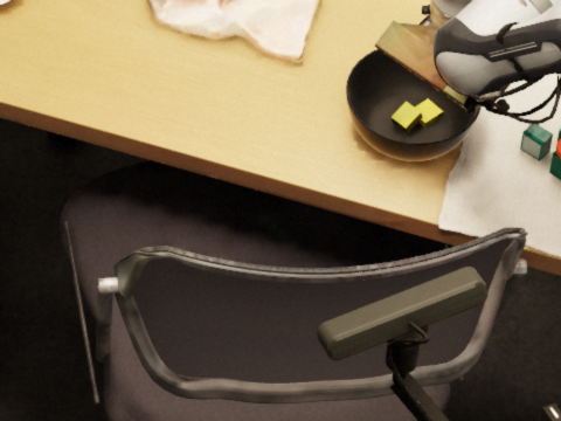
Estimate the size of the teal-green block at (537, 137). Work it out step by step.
Physical size ≈ 3.9 cm
Edge pixels: (528, 154), (544, 128)
Size in pixels = √((544 - 528)² + (154 - 128)²) = 31 px
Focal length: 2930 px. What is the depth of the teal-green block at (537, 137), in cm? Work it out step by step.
Depth = focal length · physical size / size in pixels = 2930 · 3.9 / 31 = 368.6 cm
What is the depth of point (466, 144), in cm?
371.0
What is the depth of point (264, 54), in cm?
379.0
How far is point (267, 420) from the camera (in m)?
3.696
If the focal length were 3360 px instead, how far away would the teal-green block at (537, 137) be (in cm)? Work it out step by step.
Depth = focal length · physical size / size in pixels = 3360 · 3.9 / 31 = 422.7 cm
